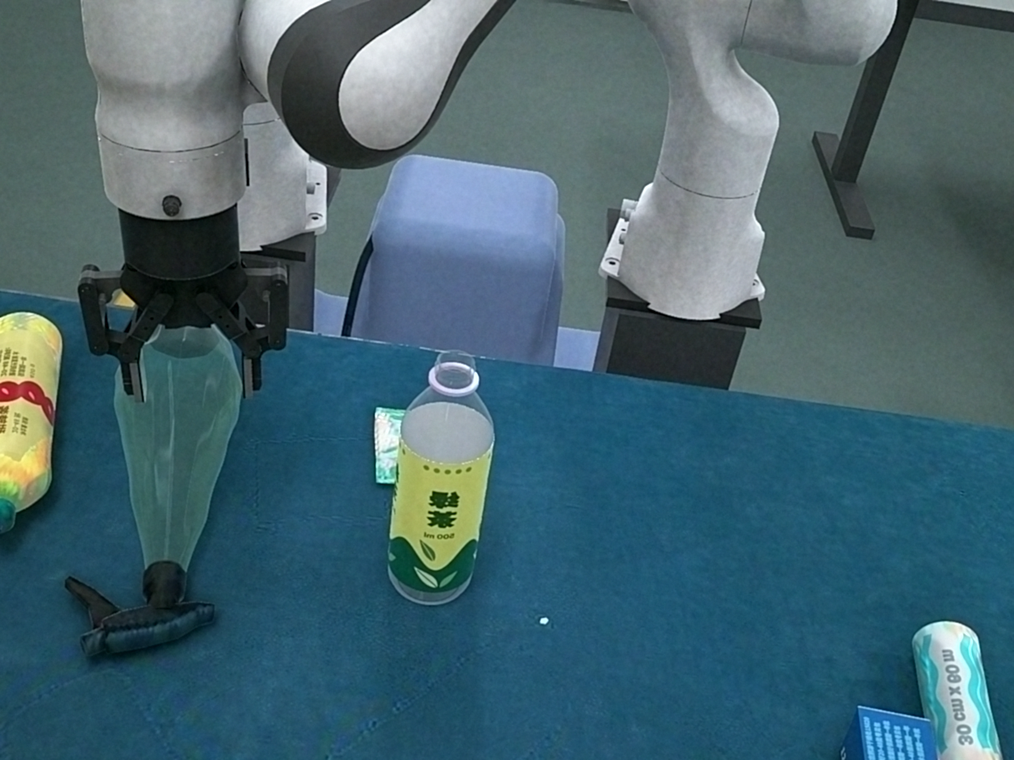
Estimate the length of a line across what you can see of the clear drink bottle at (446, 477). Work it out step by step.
True span ≈ 6.5 cm
Edges: (395, 473), (487, 481)
Span in the image = √((487 - 395)² + (481 - 473)²) = 92 px
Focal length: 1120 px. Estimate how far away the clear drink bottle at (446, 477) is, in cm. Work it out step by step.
Depth = focal length · true span / span in the image = 1120 · 6.5 / 92 = 79.1 cm
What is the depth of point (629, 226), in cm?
121.6
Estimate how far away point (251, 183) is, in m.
1.176
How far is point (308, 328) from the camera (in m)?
1.393
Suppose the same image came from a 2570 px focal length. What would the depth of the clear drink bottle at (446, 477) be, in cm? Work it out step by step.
Depth = focal length · true span / span in the image = 2570 · 6.5 / 92 = 181.6 cm
